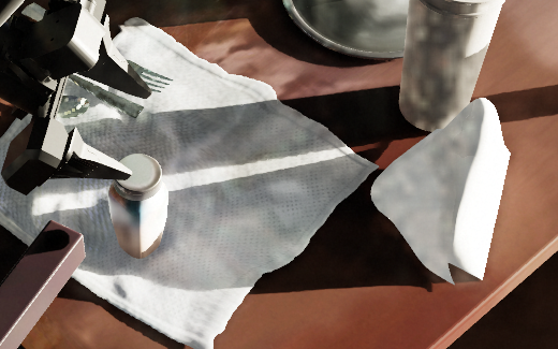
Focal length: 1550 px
Query: How far back from the lens is the spoon near 109,98?
Result: roughly 1.50 m
Query: How much distance separates the camera from the jar near 136,227?
Result: roughly 1.34 m
Query: How far off is the fork near 134,67 from whoever took this picture?
Result: roughly 1.53 m
Query: How far into the scene is the white cloth near 460,213, counting from the camera?
Result: roughly 1.39 m
Query: What's the distance to the point at 356,100 from the camera position?
Result: roughly 1.53 m
Query: What depth would a depth sensor at the camera report for the point at 313,104?
Result: roughly 1.52 m
Query: Estimate depth: the point at 508,253.
Result: roughly 1.43 m
Query: Estimate how far the white cloth near 460,213 lies from the fork near 134,67 in the physical scene.
Result: roughly 0.37 m
